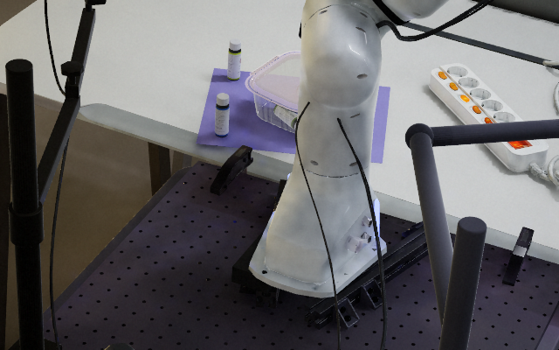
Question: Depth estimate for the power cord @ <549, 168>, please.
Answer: 2.59 m

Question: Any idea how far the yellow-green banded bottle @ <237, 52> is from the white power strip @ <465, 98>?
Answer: 0.42 m

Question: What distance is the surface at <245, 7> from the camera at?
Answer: 3.06 m

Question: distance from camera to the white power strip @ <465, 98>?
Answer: 2.74 m

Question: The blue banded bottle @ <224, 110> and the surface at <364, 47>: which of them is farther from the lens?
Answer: the blue banded bottle @ <224, 110>

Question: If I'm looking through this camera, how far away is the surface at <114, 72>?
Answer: 2.82 m

